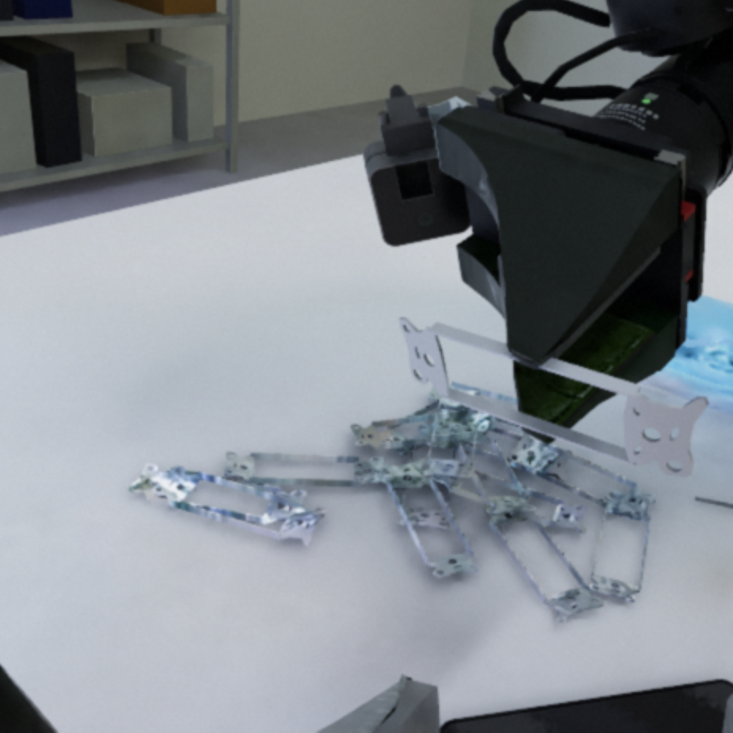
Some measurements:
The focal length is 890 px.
How far in front of the tool tip does the metal bracket @ 618,591 sit along the tool axis, ignoring sideways offset (centimetres)?
31.5cm.
Check whether the end effector's approach axis comes within 4cm of the spot at pixel 689,462. Write 1 for yes and 0 for no.
0
Along the gripper's axis, how far is the spot at pixel 626,37 ahead of the jaws (centimetres)?
28.9cm.
